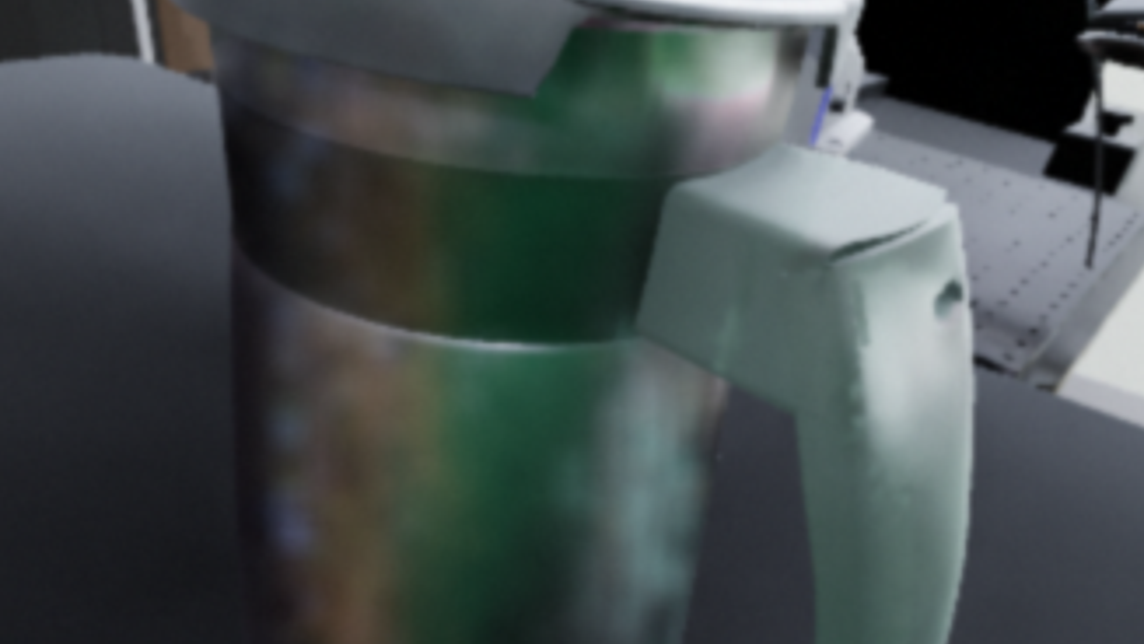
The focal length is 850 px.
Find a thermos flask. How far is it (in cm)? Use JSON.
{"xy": [428, 362], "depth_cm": 10.2}
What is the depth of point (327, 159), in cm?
9.3
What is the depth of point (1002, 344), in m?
0.569
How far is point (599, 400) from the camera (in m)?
0.108
